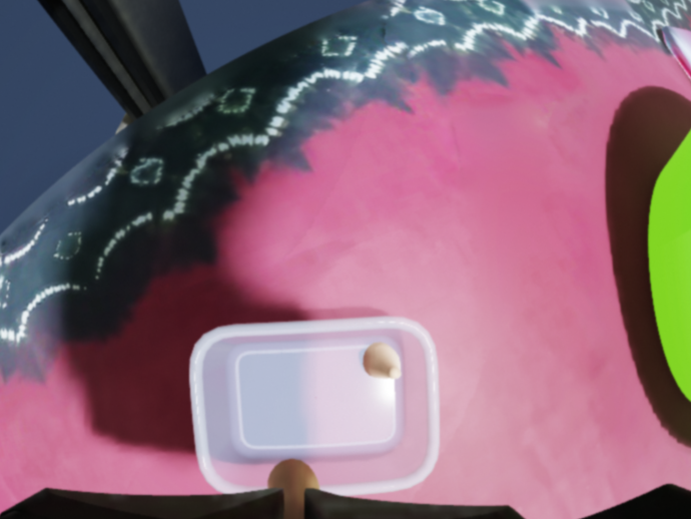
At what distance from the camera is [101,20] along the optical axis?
0.906 feet

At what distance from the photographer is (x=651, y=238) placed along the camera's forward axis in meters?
0.212

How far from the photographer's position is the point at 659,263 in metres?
0.198

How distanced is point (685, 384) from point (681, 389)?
0.020 metres

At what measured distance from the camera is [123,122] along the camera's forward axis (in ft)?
2.362

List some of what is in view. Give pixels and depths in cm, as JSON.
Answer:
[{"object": "tan incense cone", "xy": [379, 355], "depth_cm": 17.0}]

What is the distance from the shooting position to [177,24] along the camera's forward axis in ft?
1.300

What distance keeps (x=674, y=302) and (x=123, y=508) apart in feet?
0.927

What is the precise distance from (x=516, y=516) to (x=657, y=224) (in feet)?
0.912

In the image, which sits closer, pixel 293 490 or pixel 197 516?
pixel 197 516

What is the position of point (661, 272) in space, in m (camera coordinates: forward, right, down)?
(0.195, 0.217, 0.003)

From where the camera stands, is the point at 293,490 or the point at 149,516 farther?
the point at 293,490

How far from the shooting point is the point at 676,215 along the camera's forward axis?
17.8 cm

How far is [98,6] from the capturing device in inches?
10.07

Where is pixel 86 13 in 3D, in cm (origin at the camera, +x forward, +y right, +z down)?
(27.5, -26.6, -27.3)

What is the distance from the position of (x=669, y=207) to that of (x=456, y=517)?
27.2 centimetres

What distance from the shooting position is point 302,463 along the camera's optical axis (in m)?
0.111
